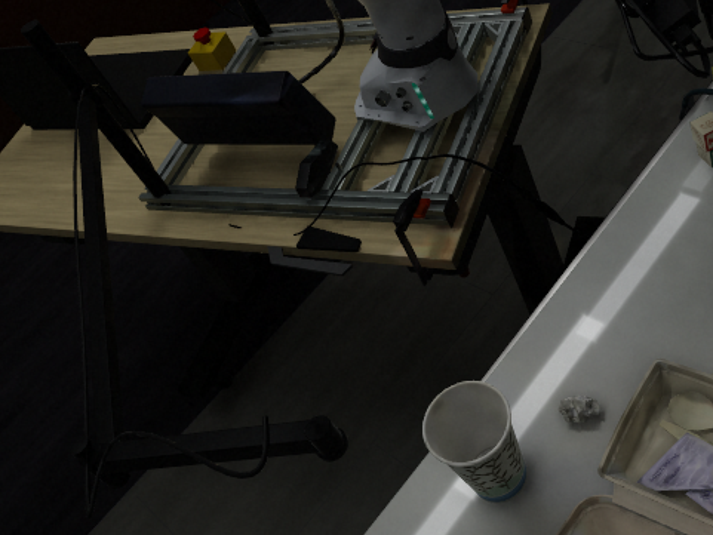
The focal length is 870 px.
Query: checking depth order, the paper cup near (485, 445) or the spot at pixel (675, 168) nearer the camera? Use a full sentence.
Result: Of the paper cup near (485, 445) and the spot at pixel (675, 168), the lower depth value goes to the paper cup near (485, 445).
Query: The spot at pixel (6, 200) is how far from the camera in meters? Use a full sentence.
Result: The photo places the spot at pixel (6, 200) at a depth of 1.88 m.
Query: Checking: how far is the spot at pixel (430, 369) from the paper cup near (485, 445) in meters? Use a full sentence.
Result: As the crow flies, the spot at pixel (430, 369) to the paper cup near (485, 445) is 1.19 m.
